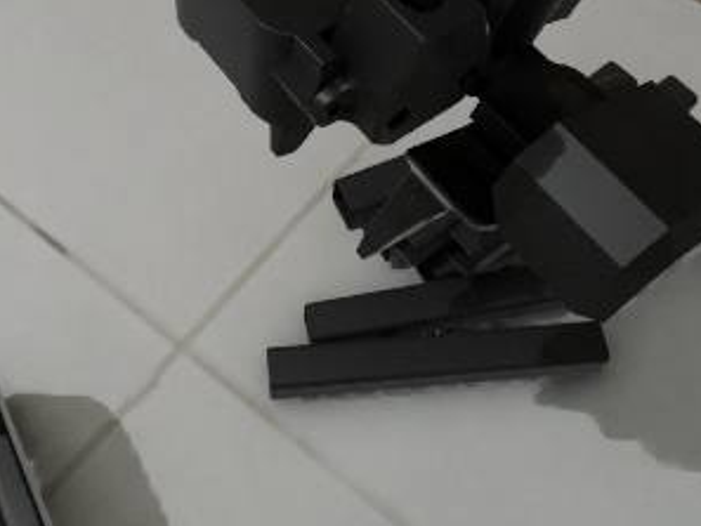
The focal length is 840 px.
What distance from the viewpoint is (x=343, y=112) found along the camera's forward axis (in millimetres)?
167

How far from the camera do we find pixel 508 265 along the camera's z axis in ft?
1.582

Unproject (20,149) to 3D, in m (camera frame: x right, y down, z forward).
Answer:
(-0.199, -0.068, 0.490)

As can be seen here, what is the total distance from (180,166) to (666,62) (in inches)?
12.53

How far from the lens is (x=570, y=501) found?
0.429 m

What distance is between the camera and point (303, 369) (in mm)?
422

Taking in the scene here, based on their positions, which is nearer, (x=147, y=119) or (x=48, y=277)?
(x=48, y=277)

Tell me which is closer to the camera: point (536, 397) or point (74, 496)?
point (74, 496)

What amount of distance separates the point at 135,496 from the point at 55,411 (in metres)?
0.061

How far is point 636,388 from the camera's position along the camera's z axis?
45.7cm

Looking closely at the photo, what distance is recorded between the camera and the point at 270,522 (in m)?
0.412

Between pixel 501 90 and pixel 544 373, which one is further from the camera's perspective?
pixel 544 373

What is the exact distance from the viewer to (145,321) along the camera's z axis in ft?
1.476

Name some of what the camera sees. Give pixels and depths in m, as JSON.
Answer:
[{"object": "black bar", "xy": [459, 366], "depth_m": 0.430}]

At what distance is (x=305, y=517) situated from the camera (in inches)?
16.32

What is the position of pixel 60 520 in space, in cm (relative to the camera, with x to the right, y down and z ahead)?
(-14.0, 12.3, 40.4)

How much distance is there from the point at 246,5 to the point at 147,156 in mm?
352
